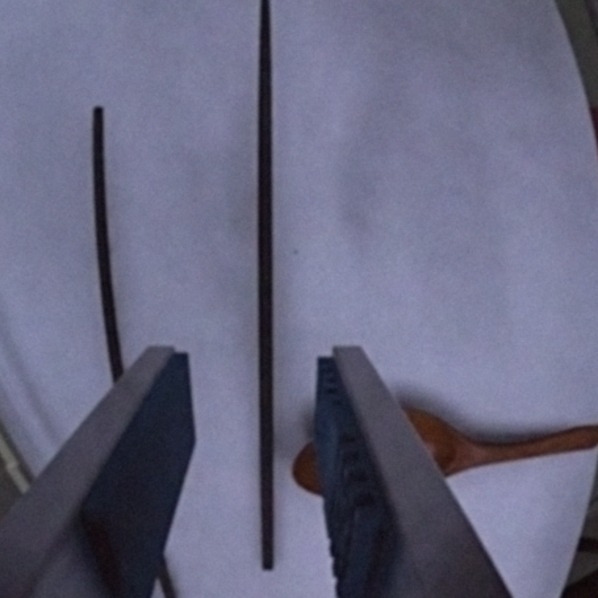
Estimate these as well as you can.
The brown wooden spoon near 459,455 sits 0.14 metres from the camera.
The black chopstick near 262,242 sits 0.12 metres from the camera.
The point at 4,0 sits 0.10 metres from the camera.
